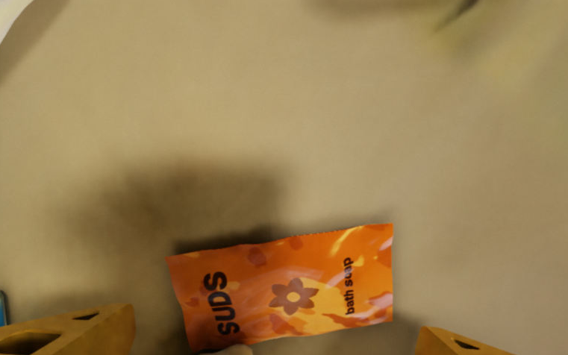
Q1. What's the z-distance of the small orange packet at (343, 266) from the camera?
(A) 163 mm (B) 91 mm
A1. B

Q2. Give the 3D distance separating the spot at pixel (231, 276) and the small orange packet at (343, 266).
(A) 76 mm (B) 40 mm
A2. B

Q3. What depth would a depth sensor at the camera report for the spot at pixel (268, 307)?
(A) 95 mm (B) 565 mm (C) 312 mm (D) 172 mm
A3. A

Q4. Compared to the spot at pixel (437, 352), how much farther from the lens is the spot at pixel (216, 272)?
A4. 21 mm

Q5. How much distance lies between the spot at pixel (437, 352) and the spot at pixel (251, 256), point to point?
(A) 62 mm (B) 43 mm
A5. A

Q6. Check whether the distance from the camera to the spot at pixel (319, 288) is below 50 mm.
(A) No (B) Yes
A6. A

